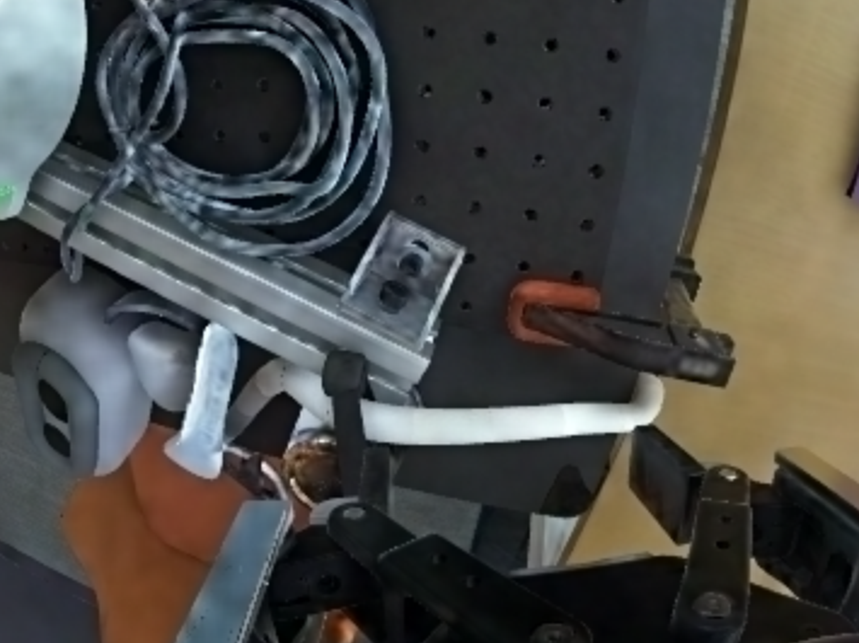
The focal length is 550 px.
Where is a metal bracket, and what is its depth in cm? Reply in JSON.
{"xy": [402, 264], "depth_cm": 24.3}
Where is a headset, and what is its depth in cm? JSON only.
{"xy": [90, 351], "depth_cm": 27.4}
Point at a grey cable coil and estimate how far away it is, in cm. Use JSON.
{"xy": [156, 180], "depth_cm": 23.2}
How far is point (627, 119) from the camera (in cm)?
19.9
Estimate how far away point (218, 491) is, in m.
1.06
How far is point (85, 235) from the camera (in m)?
0.24
